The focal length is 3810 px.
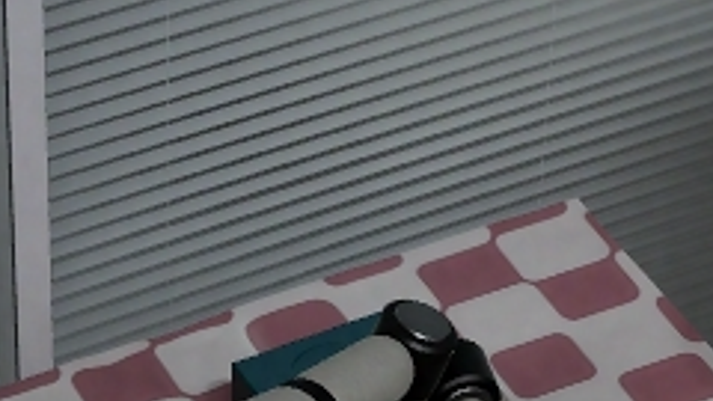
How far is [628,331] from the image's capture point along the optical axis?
3481 mm

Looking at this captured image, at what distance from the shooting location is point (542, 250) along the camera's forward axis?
11.701 ft

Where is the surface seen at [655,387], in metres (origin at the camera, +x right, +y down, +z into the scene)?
(0.268, 0.168, 3.422)

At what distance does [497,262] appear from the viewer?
355.2cm

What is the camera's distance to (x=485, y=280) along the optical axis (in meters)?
3.531

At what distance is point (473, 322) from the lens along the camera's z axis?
348.5 cm

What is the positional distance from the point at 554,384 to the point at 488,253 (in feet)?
0.624

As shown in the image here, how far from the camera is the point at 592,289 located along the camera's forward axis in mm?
3524

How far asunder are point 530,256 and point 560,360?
0.483 ft

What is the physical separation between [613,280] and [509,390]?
0.606 ft

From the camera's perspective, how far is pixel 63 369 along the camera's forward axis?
3.421m

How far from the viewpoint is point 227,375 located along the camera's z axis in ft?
11.225

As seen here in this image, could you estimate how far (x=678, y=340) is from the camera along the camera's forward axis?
3.474m

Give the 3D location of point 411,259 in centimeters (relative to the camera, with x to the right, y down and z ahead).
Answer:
(5.1, 5.5, 355.1)

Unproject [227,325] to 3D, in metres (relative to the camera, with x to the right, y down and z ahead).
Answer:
(-0.118, 0.114, 3.472)
